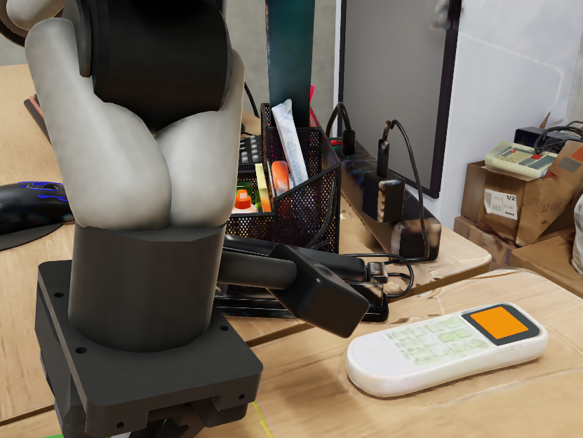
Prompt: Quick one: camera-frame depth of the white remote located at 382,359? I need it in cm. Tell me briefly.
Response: It's 37.8 centimetres away.

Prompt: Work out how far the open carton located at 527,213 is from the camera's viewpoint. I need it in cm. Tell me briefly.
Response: About 155.9 centimetres from the camera.

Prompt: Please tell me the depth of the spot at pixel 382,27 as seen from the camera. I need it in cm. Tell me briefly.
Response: Roughly 178.8 centimetres from the viewpoint.

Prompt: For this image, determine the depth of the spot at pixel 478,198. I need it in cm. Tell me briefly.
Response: About 169.9 centimetres.

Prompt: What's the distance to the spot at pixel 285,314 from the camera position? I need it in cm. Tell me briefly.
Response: About 44.7 centimetres.

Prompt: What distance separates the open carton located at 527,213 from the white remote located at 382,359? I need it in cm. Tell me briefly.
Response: Estimated: 132.6 centimetres.

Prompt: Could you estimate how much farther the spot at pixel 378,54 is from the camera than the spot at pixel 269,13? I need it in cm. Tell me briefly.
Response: The spot at pixel 378,54 is farther by 140.2 centimetres.

